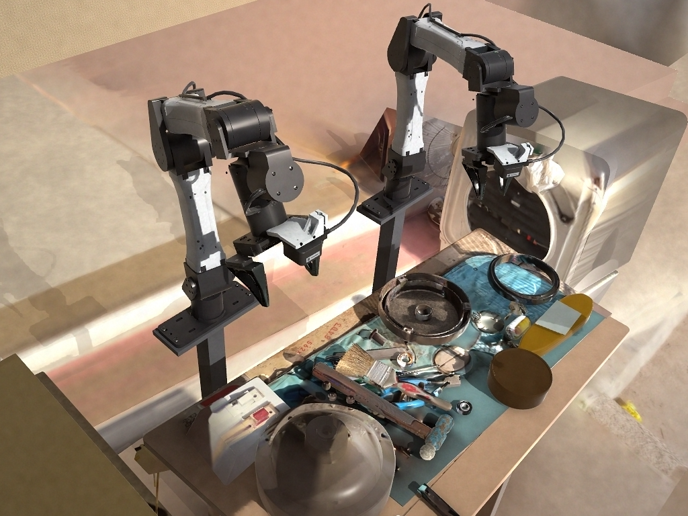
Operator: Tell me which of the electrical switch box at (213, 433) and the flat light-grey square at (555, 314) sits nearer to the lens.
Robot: The electrical switch box.
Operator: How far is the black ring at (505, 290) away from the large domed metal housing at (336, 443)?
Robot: 2.0 ft.
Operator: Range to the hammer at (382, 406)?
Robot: 4.0 ft.
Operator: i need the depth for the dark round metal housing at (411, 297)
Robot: 4.8 ft.
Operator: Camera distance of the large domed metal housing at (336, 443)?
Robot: 3.5 ft.
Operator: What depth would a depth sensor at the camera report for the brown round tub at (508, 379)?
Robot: 4.2 ft.
